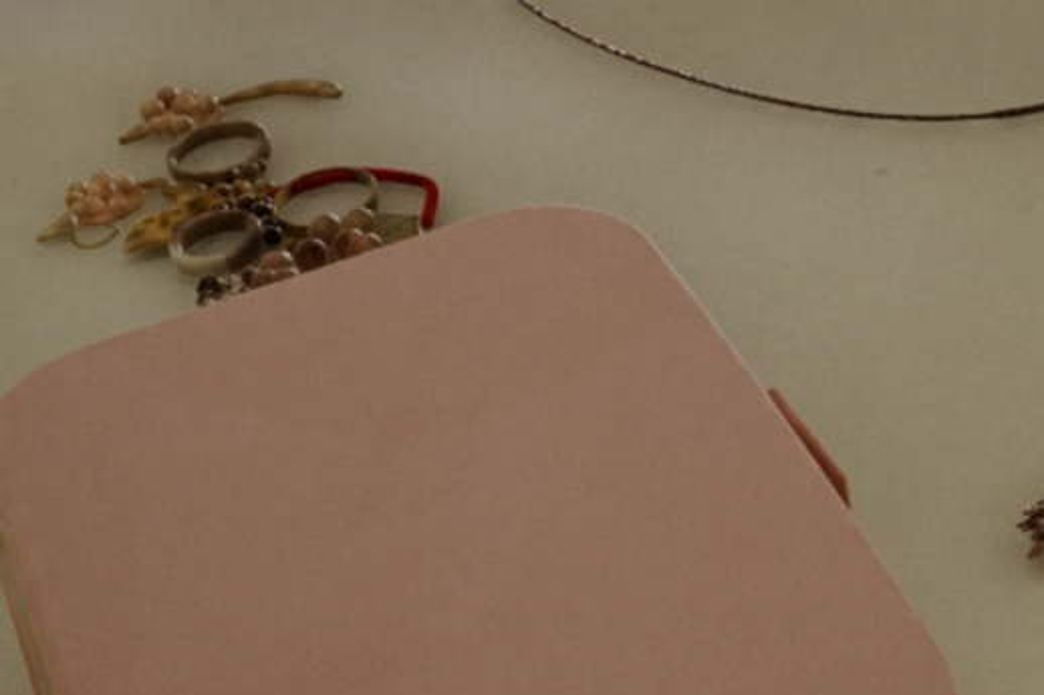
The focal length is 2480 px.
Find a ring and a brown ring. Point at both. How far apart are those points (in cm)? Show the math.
Ring: at (216, 268), depth ~ 50.5 cm
Brown ring: at (190, 140), depth ~ 54.6 cm
Offset across the image ~ 3.5 cm
Depth offset = 54.6 - 50.5 = 4.1 cm
Distance = sqrt(offset across the image**2 + depth offset**2) = sqrt(3.5**2 + 4.1**2) = 5.4 cm
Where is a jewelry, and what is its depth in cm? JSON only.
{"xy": [404, 226], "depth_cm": 50.6}
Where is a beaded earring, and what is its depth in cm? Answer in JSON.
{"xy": [105, 200], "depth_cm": 53.1}
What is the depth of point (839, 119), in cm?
52.3
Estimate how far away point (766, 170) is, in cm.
51.1
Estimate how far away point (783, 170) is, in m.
0.511
